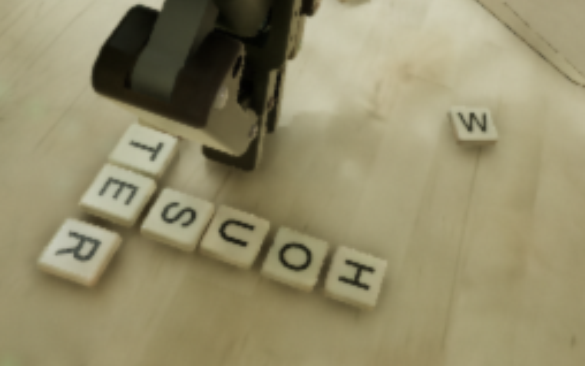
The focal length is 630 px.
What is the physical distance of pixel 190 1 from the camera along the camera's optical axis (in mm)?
145

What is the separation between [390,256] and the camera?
0.769 feet

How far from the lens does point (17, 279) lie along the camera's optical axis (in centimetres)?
21.7

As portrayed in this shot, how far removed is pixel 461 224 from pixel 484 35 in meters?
0.117

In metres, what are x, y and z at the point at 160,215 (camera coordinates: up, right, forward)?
(-0.011, -0.045, 0.229)

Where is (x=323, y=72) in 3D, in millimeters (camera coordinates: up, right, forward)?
(50, 15, 283)

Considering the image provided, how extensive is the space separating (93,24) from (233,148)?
0.135 m

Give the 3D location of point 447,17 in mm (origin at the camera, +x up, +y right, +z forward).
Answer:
(86, 80, 316)

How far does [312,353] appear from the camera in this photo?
0.211m

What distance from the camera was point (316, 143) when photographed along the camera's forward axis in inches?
10.25

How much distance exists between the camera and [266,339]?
0.213 m

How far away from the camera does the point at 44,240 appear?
0.738ft

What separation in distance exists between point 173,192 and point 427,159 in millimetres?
103

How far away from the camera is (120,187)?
0.234 meters

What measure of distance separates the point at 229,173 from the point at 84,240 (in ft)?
0.184

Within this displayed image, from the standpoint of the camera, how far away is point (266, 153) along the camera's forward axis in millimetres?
255
